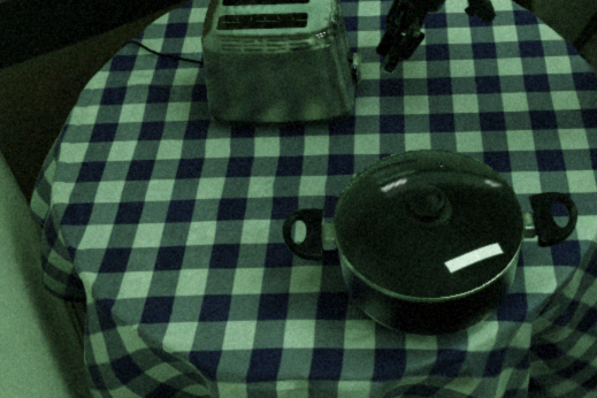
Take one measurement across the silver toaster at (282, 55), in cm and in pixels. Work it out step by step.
Real size ≈ 25.5 cm
Edge pixels: (202, 55), (359, 55)
Size in pixels = 359 − 202 = 157 px
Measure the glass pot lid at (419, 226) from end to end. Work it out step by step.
Real size ≈ 24.4 cm
Edge pixels: (333, 226), (524, 226)
Size in pixels = 524 − 333 = 191 px
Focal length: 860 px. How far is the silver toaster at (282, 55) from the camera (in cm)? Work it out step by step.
Distance from the camera = focal length × real size / size in pixels = 860 × 25.5 / 157 = 139.7 cm
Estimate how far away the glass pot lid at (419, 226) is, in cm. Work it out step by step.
Distance from the camera = focal length × real size / size in pixels = 860 × 24.4 / 191 = 109.9 cm
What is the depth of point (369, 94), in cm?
144.3
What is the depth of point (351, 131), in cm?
138.9
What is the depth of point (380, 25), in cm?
156.3
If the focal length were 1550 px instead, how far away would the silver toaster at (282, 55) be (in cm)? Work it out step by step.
Distance from the camera = focal length × real size / size in pixels = 1550 × 25.5 / 157 = 251.8 cm
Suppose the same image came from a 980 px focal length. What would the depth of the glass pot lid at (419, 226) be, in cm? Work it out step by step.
Distance from the camera = focal length × real size / size in pixels = 980 × 24.4 / 191 = 125.2 cm
